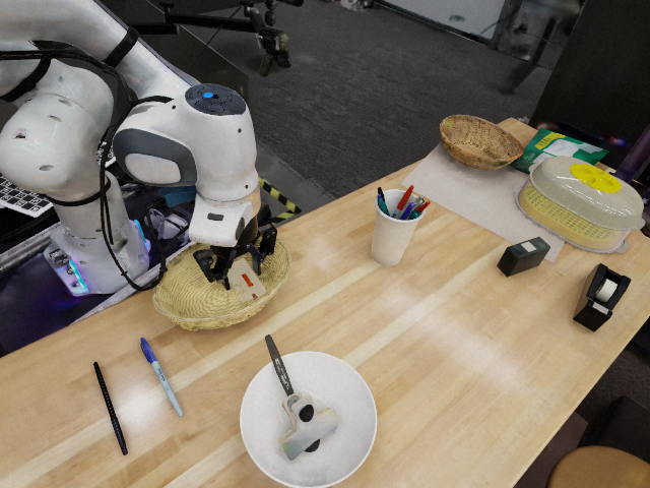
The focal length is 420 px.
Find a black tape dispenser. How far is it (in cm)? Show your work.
Position in the image: (612, 285)
Edges: (583, 288), (614, 306)
Span in pixels = sqrt((614 - 583)^2 + (306 - 288)^2) = 36 px
Actual span ≈ 6.9 cm
Distance = focal length * actual span / span in pixels = 420 * 6.9 / 36 = 80.5 cm
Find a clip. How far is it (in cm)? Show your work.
Position in the image: (304, 432)
Edges: (285, 398), (315, 440)
Span in pixels = sqrt((315 - 285)^2 + (440 - 398)^2) = 52 px
Actual span ≈ 6.6 cm
Distance = focal length * actual span / span in pixels = 420 * 6.6 / 52 = 53.3 cm
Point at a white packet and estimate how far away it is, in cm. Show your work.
Position in the image: (244, 282)
Edges: (233, 288), (255, 274)
Span in pixels = sqrt((255 - 233)^2 + (288 - 274)^2) = 26 px
Actual span ≈ 4.7 cm
Distance = focal length * actual span / span in pixels = 420 * 4.7 / 26 = 75.9 cm
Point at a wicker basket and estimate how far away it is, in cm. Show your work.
Position in the image: (467, 127)
Edges: (439, 127), (515, 159)
Span in pixels = sqrt((515 - 439)^2 + (159 - 127)^2) = 82 px
Actual span ≈ 21.3 cm
Distance = focal length * actual span / span in pixels = 420 * 21.3 / 82 = 109.1 cm
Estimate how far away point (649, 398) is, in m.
1.735
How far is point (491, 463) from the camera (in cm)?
59.1
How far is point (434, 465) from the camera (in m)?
0.582
